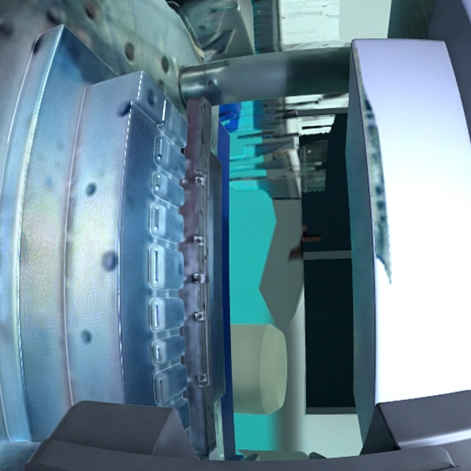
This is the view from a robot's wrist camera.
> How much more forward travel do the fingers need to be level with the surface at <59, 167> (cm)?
Still 2.2cm.
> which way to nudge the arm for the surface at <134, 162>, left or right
Left!
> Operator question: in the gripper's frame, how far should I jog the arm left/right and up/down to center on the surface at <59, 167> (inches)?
It's 3.8in to the left and 5.1in up.
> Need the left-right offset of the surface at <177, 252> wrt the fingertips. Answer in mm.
Roughly 54mm to the left.
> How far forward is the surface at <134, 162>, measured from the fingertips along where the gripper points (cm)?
Roughly 3.2cm.
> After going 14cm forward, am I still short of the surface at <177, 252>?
no
